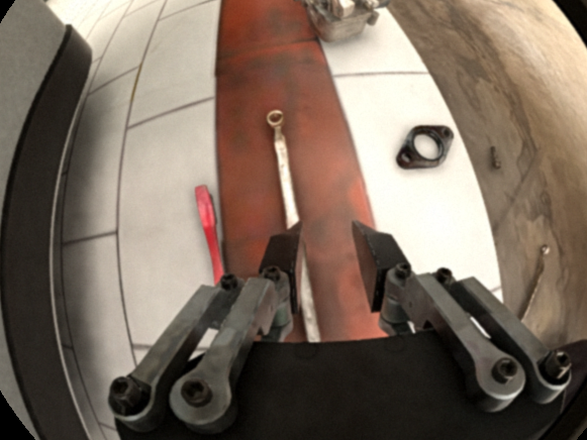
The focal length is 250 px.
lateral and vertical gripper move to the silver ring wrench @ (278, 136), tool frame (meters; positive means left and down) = 0.034, -0.046
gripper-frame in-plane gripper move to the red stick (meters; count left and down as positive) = 0.085, -0.010
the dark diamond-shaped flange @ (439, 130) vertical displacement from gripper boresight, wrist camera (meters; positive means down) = -0.056
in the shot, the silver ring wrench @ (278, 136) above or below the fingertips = above
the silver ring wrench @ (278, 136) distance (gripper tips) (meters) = 0.075
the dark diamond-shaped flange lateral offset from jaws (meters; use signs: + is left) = -0.096
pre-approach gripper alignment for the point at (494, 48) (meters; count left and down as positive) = -0.294, -0.216
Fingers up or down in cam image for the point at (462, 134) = up
